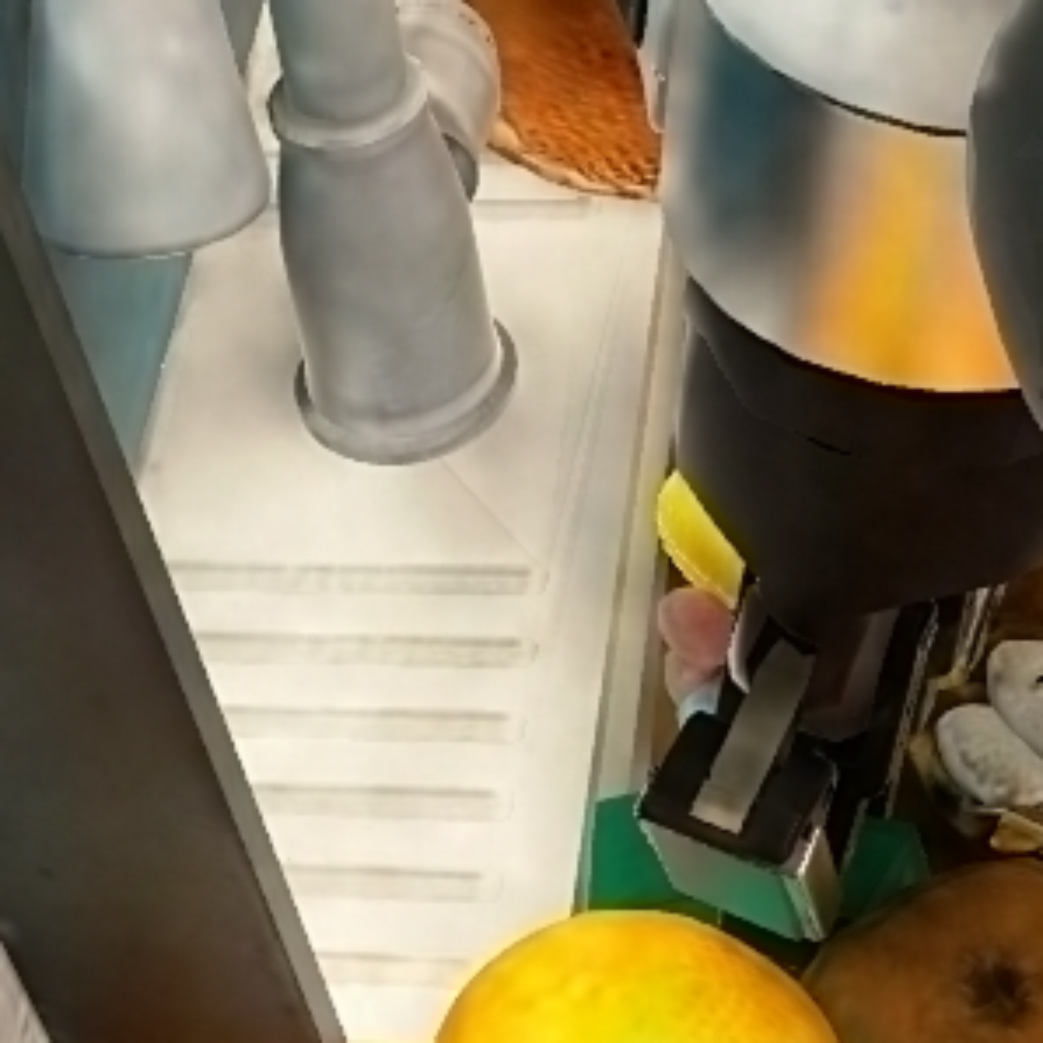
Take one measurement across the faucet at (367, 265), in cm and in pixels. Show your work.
Real size ~ 3.7 cm
Endpoints: (287, 279), (475, 247)
Size in pixels = sqrt((475 - 287)**2 + (279 - 247)**2) = 191 px
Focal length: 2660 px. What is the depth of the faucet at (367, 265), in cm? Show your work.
Depth = focal length * real size / size in pixels = 2660 * 3.7 / 191 = 51.5 cm
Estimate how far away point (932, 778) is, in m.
0.56
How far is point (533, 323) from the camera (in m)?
0.56
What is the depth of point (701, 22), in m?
0.38
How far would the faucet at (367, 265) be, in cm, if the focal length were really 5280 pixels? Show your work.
Depth = focal length * real size / size in pixels = 5280 * 3.7 / 191 = 102.3 cm
